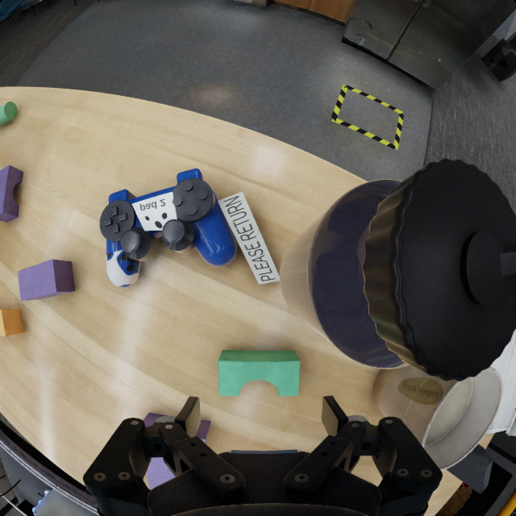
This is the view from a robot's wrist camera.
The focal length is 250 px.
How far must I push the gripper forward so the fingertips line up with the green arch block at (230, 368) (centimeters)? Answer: 4.3 cm
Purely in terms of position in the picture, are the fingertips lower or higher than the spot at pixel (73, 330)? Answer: Lower
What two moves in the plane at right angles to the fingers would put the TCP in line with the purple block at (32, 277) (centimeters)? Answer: Left by 26.6 cm, up by 8.7 cm
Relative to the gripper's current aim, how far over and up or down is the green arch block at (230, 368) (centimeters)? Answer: Left by 2.7 cm, up by 1.2 cm
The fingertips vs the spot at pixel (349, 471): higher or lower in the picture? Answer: Higher
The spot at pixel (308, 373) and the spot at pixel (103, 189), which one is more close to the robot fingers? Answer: The spot at pixel (308, 373)
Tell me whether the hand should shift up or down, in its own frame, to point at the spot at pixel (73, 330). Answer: Up
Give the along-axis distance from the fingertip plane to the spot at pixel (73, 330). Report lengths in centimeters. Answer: 7.5 cm
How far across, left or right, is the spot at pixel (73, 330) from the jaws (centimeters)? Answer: Left by 22.8 cm
